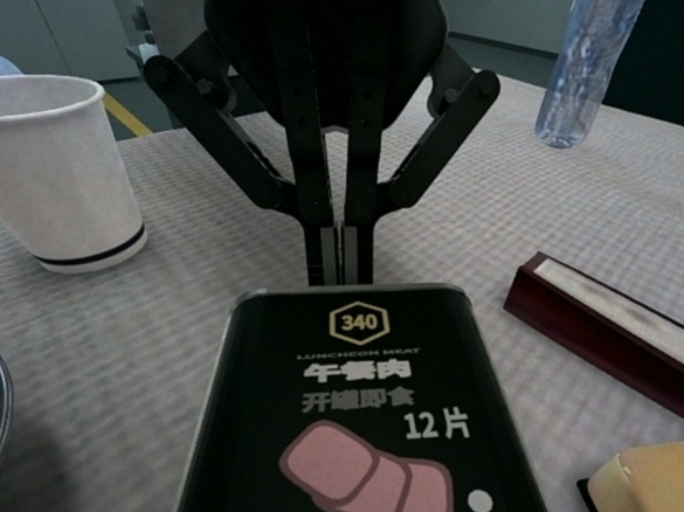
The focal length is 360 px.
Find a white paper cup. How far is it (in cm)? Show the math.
Pixel: (70, 213)
Opposite edges: (9, 76), (69, 273)
Size in the image = sqrt((69 - 9)^2 + (273 - 76)^2) = 206 px
True size ≈ 10.6 cm
Distance from the camera = focal length * true size / size in the image = 360 * 10.6 / 206 = 18.5 cm
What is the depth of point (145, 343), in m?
0.176
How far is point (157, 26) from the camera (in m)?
0.475
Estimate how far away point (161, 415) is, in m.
0.151
